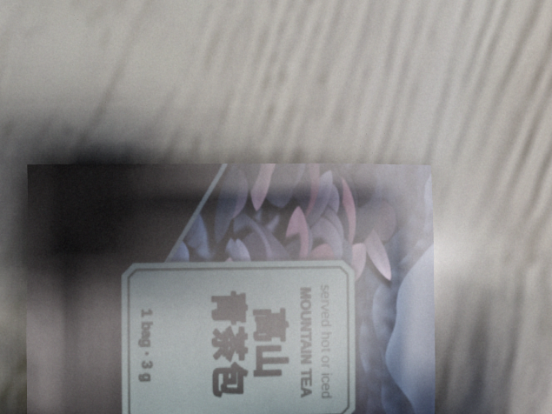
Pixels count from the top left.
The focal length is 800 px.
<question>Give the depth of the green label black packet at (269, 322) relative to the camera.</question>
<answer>~17.6 cm</answer>
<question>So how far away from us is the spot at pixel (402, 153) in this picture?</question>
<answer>~18.3 cm</answer>
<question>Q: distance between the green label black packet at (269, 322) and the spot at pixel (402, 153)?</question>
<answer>~4.9 cm</answer>
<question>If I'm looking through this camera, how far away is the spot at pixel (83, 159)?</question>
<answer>~17.9 cm</answer>
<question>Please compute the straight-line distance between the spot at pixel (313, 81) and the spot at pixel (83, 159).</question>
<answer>~5.5 cm</answer>
